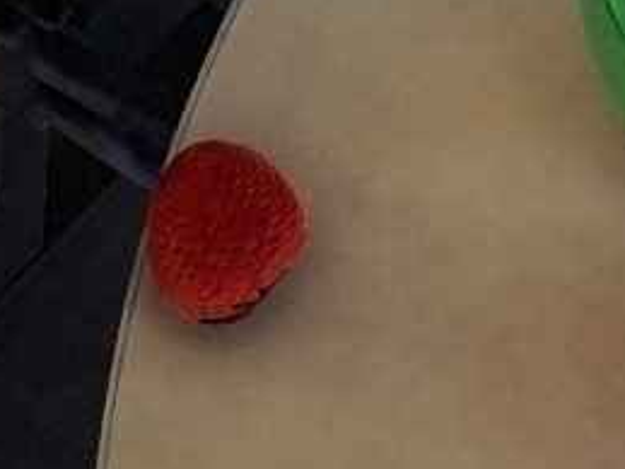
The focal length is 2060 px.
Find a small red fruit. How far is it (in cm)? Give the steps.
Pixel: (237, 228)
Opposite edges: (161, 294), (274, 164)
Apparent size = √((274 - 161)² + (294 - 164)²) = 172 px
True size ≈ 4.7 cm
Distance = focal length · true size / apparent size = 2060 · 4.7 / 172 = 56.3 cm
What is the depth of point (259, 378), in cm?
59.0
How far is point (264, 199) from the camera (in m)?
0.558
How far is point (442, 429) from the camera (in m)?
0.596
